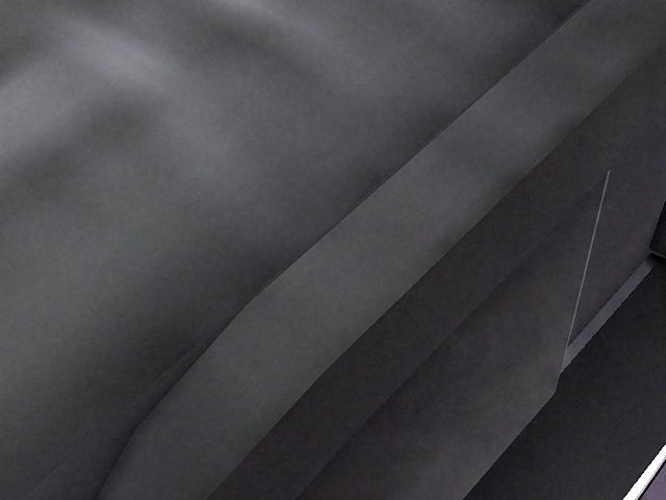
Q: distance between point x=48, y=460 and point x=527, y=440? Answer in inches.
Approximately 15.5 inches.
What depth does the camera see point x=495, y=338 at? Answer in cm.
About 6.0 centimetres.
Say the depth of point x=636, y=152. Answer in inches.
Maybe 12.1 inches.
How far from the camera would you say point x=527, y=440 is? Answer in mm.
397 millimetres, roughly.
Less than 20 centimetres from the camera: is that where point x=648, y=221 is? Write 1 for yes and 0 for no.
0
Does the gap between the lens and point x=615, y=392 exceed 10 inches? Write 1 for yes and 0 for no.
1
